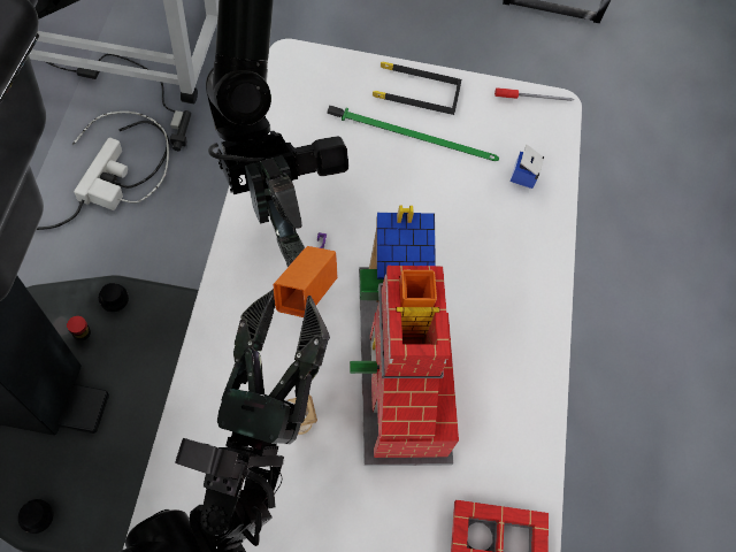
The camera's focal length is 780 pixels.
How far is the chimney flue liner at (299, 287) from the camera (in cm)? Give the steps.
Actual size ≈ 10.2 cm
Edges: (278, 312), (333, 250)
Size in pixels = √((333 − 278)² + (312 − 250)²) = 83 px
Depth = focal length × actual size / size in pixels = 780 × 10.2 / 83 = 95.9 cm
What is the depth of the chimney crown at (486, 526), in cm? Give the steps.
Actual size ≈ 13.4 cm
Edges: (453, 526), (548, 526)
Size in pixels = 548 − 453 = 95 px
Depth = focal length × actual size / size in pixels = 780 × 13.4 / 95 = 110.0 cm
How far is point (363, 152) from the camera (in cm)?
138.8
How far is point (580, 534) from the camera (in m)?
1.902
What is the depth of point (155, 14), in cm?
250.6
